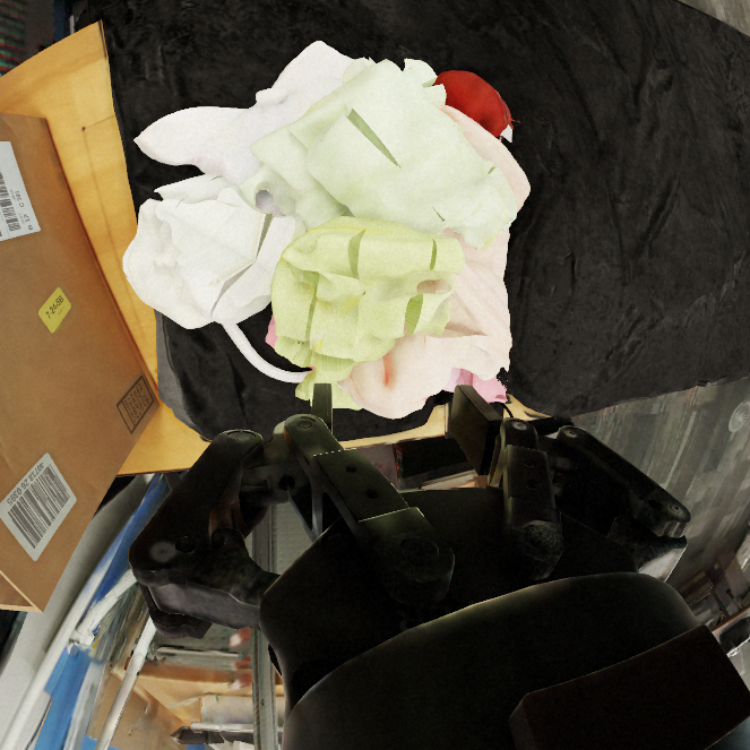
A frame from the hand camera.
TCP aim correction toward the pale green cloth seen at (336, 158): 19 mm left / 120 mm up
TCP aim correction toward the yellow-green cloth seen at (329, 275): 25 mm left / 44 mm up
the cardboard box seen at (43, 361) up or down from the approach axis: down
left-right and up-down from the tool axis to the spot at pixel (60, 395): 261 mm left / 52 mm down
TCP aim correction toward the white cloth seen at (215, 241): 117 mm left / 65 mm up
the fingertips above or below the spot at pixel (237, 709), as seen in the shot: above
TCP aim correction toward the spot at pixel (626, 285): 353 mm right / 42 mm up
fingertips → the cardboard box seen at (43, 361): 302 mm
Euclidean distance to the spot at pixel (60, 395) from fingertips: 298 mm
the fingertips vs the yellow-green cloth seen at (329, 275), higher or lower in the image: lower
